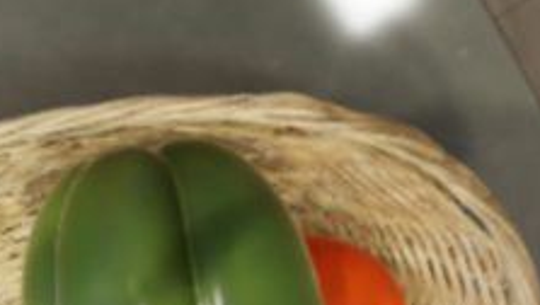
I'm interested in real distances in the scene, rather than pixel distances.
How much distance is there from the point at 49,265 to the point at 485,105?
159 millimetres

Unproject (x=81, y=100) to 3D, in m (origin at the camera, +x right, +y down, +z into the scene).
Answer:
(-0.062, -0.017, 0.237)

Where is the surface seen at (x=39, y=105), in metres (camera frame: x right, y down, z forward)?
(-0.076, -0.016, 0.235)

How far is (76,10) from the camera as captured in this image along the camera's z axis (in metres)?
0.229

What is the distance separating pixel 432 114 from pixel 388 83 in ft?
0.064

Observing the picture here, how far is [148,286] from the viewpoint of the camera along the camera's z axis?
0.168 m

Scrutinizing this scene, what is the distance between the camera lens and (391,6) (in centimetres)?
25.0

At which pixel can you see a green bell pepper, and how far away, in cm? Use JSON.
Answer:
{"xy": [197, 279], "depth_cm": 17.5}

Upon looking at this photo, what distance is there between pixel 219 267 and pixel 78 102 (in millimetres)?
91

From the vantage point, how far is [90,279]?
17.0 centimetres

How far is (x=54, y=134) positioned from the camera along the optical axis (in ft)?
0.587

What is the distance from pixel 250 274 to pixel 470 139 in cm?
12.2

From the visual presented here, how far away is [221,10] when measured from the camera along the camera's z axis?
0.239m

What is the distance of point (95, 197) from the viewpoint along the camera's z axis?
18.0cm

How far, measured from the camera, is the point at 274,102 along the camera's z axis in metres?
0.190
